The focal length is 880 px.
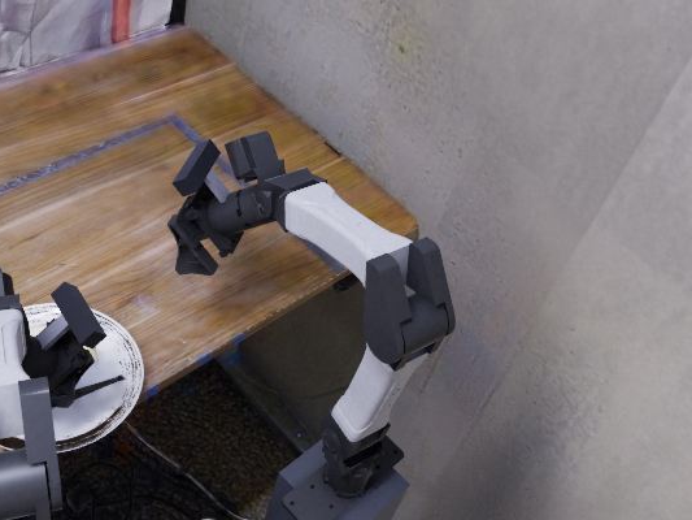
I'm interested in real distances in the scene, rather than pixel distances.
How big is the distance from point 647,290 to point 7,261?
1026 millimetres

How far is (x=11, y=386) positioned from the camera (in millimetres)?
829

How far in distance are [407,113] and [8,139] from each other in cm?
72.7

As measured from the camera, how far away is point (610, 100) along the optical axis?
129.5cm

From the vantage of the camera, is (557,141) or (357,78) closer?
(557,141)

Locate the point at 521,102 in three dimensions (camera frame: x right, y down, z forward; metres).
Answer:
(0.283, -0.255, 1.413)

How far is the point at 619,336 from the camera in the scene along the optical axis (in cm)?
145.7

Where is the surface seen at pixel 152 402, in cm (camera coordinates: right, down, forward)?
(-50.5, 37.1, 230.7)

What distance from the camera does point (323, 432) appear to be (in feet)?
3.969

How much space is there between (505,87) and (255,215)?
1.626ft

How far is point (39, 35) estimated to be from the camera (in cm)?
172.1

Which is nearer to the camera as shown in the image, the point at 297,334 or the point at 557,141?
the point at 557,141

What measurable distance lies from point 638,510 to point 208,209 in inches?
37.82

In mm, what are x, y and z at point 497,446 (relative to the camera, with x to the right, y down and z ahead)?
(312, 383, 1799)

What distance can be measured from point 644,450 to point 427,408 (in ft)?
1.728

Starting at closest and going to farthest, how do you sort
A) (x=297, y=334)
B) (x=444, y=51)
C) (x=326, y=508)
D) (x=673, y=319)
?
1. (x=326, y=508)
2. (x=673, y=319)
3. (x=444, y=51)
4. (x=297, y=334)

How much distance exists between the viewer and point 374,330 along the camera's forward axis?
3.308 feet

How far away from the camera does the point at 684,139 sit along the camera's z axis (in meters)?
1.234

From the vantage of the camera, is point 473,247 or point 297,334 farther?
point 297,334

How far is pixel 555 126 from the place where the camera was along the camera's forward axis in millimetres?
1385

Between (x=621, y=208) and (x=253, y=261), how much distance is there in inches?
24.52

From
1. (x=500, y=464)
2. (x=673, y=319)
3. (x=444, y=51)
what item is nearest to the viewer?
(x=673, y=319)

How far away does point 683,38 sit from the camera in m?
1.178
